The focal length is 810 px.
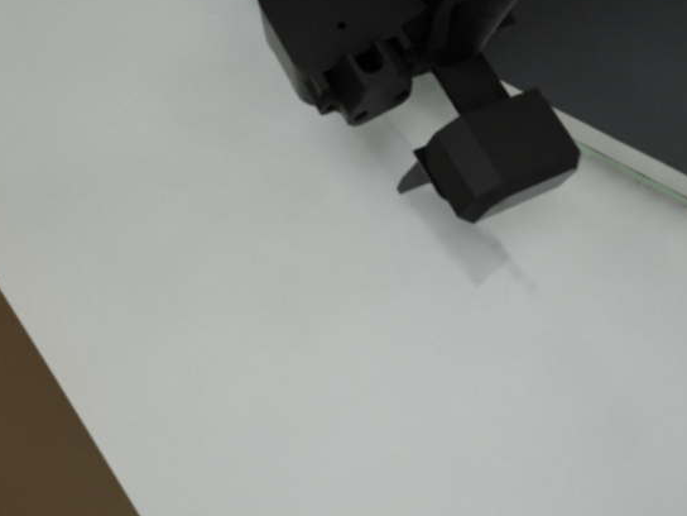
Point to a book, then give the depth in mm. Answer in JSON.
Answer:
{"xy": [628, 171], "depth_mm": 477}

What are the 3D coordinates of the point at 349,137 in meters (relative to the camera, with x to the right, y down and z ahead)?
(0.003, -0.074, 0.497)

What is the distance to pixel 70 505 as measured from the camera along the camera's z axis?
3.720ft

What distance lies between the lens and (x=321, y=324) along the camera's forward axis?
0.47 m

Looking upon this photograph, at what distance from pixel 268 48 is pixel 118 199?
0.444 ft

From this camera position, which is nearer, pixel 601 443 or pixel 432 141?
pixel 432 141

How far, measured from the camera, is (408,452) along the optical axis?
451 millimetres

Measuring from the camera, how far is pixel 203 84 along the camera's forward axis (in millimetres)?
509

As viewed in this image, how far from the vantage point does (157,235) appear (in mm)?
486

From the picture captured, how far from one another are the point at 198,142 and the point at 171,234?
61mm

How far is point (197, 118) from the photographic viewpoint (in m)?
0.50

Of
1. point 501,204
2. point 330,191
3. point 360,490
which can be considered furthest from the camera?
point 330,191

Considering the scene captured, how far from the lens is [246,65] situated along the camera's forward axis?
20.12 inches

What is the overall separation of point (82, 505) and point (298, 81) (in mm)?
978

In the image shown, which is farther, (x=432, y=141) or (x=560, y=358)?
(x=560, y=358)

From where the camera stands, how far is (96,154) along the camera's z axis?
1.640 ft

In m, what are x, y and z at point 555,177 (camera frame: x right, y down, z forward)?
(0.090, -0.034, 0.348)

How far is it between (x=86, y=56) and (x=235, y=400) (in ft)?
0.80
